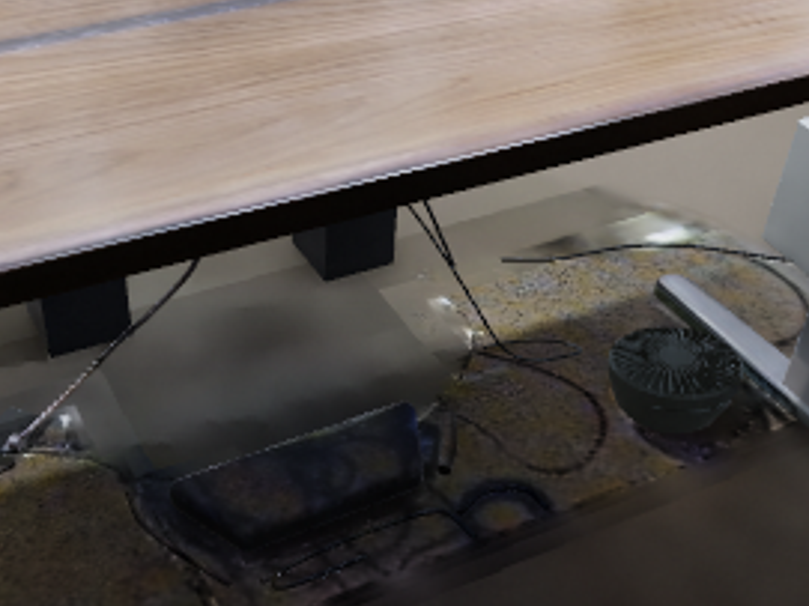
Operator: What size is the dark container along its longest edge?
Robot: 0.35 m
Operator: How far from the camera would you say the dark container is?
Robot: 1.69 m
